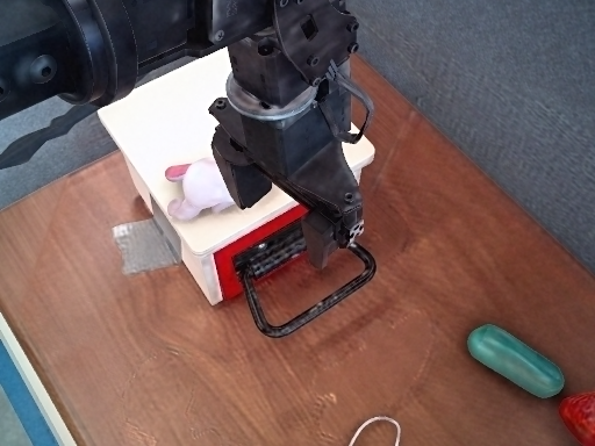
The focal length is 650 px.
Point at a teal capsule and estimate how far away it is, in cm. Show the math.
Location: (493, 346)
Edge pixels: (505, 377), (526, 346)
Span in pixels = √((526 - 505)² + (377 - 346)²) = 37 px
Physical span ≈ 2.7 cm
Depth = focal length · physical span / span in pixels = 650 · 2.7 / 37 = 47.4 cm
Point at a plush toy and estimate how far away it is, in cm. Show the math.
Location: (205, 180)
Edge pixels: (189, 163), (201, 210)
Span in pixels = √((201 - 189)² + (210 - 163)²) = 49 px
Physical span ≈ 3.1 cm
Depth = focal length · physical span / span in pixels = 650 · 3.1 / 49 = 41.1 cm
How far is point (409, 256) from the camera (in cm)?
52.9
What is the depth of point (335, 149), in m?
0.315
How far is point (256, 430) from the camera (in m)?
0.460
